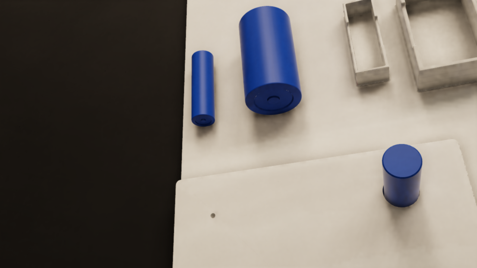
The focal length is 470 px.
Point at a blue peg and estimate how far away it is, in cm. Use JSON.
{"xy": [405, 157], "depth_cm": 19.9}
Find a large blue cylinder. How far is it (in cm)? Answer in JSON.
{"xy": [278, 89], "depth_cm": 26.3}
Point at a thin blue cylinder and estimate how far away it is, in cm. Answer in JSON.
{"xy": [205, 93], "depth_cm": 29.1}
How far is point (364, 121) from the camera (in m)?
0.267
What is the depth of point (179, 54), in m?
0.340
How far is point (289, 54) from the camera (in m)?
0.271
